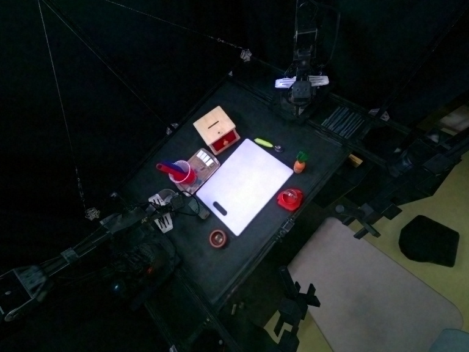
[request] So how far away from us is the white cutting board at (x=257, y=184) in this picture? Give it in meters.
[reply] 0.794 metres
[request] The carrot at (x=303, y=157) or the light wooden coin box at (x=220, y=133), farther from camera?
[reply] the light wooden coin box
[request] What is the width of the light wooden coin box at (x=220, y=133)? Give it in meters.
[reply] 0.146 metres
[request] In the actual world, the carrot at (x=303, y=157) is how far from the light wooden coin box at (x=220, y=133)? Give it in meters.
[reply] 0.362 metres
